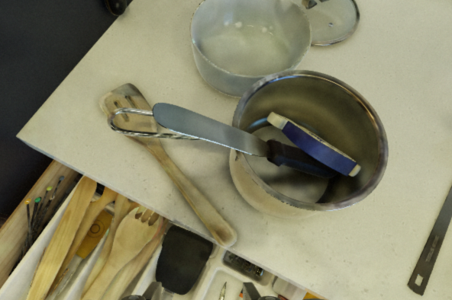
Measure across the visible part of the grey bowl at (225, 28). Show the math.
True size ≈ 18.8 cm
Edges: (195, 62), (300, 7)
Apparent size = sqrt((300 - 195)^2 + (62 - 7)^2) = 119 px
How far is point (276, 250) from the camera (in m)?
0.35
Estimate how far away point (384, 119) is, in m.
0.43
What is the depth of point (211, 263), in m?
0.45
